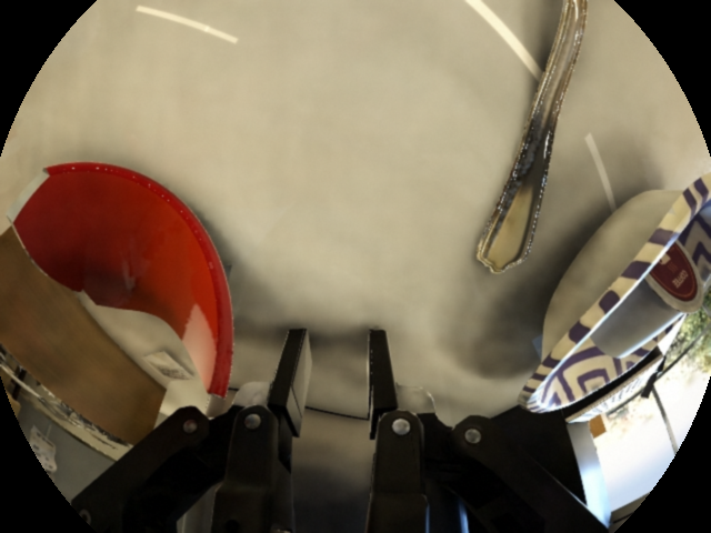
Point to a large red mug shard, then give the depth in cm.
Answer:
[82,240], 5.2 cm

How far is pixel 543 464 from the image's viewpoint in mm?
133

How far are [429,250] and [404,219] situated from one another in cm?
1.4

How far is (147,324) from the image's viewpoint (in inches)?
4.04

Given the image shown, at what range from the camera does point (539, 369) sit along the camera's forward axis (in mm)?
60

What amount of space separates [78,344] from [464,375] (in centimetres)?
24.2

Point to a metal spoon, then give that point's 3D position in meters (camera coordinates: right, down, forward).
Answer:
(509,248), at (0.049, -0.006, 0.072)

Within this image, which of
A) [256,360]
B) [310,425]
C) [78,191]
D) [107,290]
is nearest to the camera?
[78,191]

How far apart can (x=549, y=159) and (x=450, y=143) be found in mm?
31

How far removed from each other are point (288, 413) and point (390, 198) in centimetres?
6.8

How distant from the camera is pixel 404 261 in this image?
7.9cm

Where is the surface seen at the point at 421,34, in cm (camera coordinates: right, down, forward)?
(1.5, -5.1, 3.9)

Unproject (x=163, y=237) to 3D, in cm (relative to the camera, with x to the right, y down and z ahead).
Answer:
(-5.8, -0.9, 6.3)

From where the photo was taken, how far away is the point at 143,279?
0.243 feet

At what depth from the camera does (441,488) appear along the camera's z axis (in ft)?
0.494

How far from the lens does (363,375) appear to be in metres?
0.126

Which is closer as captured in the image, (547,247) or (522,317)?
(547,247)

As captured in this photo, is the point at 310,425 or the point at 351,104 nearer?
the point at 351,104

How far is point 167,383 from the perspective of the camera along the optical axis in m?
0.154
